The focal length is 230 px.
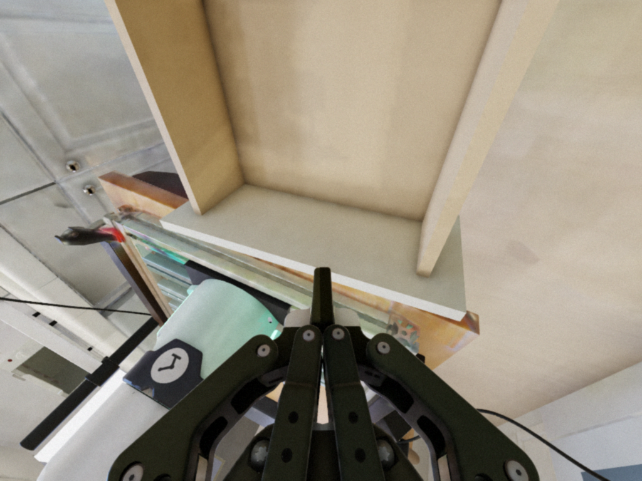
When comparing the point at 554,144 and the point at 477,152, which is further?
the point at 554,144

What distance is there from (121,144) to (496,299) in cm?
175.6

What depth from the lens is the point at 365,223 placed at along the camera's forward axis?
0.907 feet

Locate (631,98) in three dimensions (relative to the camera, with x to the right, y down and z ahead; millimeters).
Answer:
(848, -387, 640)

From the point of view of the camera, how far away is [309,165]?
287 millimetres

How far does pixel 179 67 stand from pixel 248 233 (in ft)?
0.549

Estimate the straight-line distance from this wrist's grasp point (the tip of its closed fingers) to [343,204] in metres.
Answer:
0.178

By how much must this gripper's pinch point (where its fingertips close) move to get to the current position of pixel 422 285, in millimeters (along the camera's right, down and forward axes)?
(89, 17, 65)

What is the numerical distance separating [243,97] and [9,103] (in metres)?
0.732

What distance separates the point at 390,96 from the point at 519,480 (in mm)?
247

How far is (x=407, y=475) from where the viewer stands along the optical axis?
2.71 inches

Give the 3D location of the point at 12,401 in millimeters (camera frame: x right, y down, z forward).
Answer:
(-1510, 788, 1150)

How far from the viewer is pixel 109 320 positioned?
0.881m

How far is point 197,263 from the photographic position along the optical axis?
0.348m

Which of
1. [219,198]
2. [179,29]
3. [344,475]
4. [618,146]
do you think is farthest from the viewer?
[618,146]

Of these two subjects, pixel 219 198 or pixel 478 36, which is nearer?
pixel 478 36

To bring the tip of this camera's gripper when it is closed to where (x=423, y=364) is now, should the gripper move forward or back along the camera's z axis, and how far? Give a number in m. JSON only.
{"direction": "back", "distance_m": 0.053}

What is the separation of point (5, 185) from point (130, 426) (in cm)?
77.0

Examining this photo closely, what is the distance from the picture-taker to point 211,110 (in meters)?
0.263

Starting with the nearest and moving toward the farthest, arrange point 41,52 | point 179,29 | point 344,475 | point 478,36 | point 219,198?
point 344,475 → point 478,36 → point 179,29 → point 219,198 → point 41,52

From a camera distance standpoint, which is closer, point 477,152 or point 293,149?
point 477,152

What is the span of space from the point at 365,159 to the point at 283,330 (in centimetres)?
20.9

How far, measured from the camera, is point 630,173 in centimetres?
73.4

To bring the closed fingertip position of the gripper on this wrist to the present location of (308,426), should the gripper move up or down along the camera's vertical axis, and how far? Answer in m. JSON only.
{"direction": "down", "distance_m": 0.035}

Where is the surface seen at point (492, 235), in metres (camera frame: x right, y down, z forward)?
(0.744, -0.020, 1.018)

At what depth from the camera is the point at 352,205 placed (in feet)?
0.983

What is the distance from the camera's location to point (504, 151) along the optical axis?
818 mm
